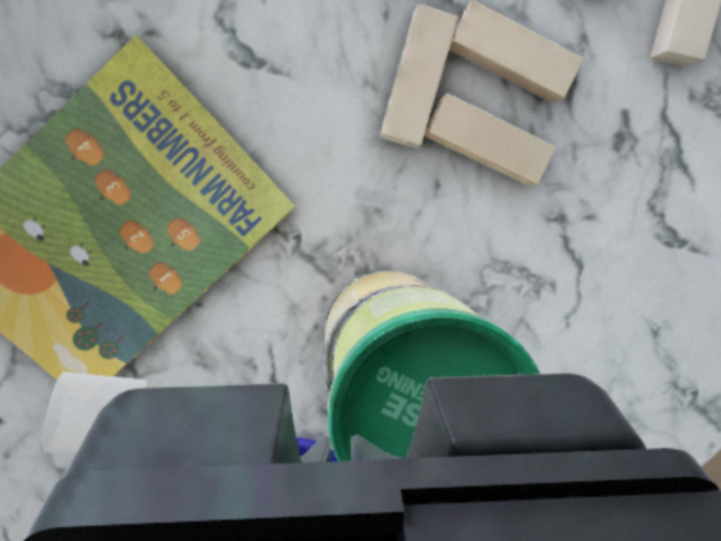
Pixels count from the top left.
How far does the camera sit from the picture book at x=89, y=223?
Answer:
27.6 cm
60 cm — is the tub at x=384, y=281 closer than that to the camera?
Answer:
yep
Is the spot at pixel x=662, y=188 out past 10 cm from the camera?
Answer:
yep
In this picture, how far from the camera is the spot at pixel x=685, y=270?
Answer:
31.8 cm
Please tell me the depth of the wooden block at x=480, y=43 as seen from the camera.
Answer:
27.4 cm
